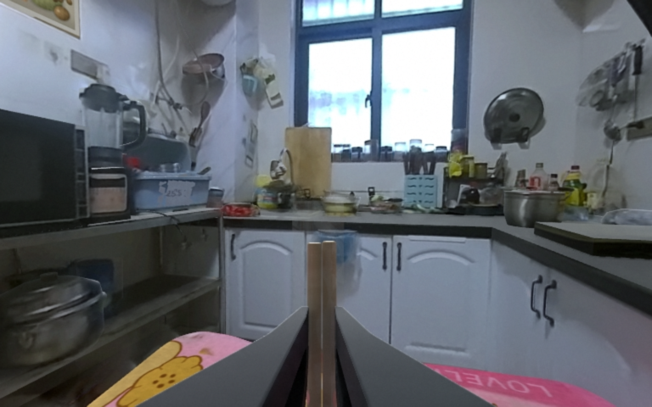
From this vantage point, how far off is point column 82, row 217 (cm)? Roughly is fine. 86cm.
Quick one: depth of point column 387, row 367 (cm)? Roughly is fine. 5cm.
What's the distance between point column 82, row 217 and point column 205, row 399 (cm)? Roughly is fine. 107cm.
What's the camera depth reading for point column 76, row 184 (cm)? Roughly is fine. 84cm.
